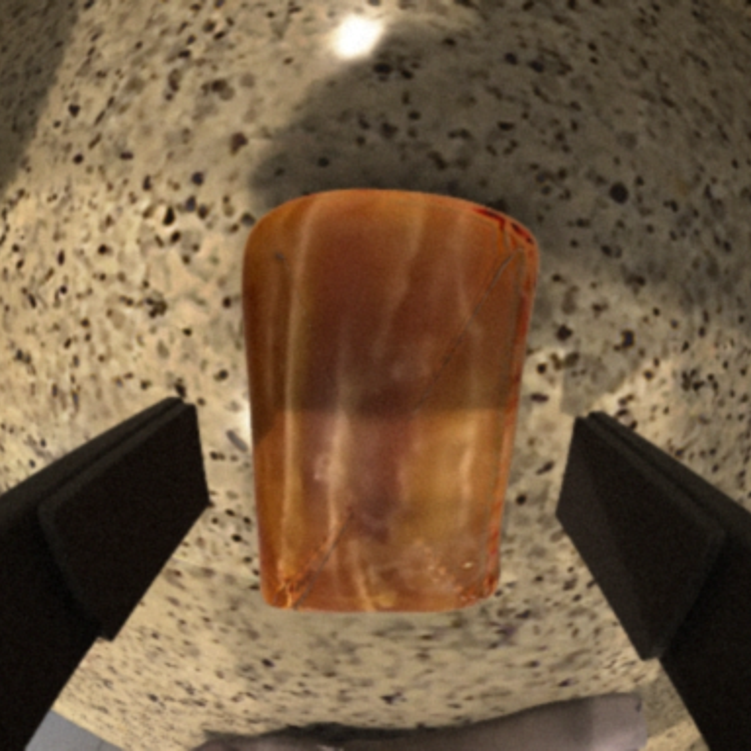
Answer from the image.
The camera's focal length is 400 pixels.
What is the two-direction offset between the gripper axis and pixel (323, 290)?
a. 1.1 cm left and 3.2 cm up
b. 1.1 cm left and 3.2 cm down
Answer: a
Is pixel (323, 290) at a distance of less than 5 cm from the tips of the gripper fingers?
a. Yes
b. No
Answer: a
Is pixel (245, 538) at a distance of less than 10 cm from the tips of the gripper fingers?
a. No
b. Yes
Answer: b
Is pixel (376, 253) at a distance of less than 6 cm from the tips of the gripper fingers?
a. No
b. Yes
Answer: b
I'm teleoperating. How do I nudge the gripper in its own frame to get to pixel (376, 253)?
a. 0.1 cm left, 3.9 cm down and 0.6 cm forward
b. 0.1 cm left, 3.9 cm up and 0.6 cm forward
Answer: b
